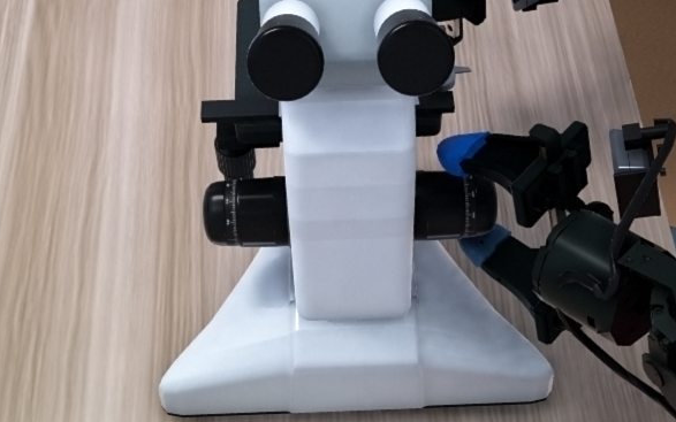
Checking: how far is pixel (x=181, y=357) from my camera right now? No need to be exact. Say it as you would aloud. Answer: Seventy-six centimetres.
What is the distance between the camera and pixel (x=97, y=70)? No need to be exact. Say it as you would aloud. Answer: Ninety-eight centimetres.
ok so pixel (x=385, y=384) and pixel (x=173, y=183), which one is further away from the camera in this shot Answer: Pixel (x=173, y=183).
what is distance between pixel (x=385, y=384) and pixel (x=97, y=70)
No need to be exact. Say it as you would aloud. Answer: Forty centimetres.
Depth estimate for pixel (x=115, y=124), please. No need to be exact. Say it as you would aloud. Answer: Ninety-four centimetres.
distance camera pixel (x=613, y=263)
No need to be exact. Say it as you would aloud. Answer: Fifty-nine centimetres.
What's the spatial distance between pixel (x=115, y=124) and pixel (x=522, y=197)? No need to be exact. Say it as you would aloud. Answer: Forty-three centimetres.
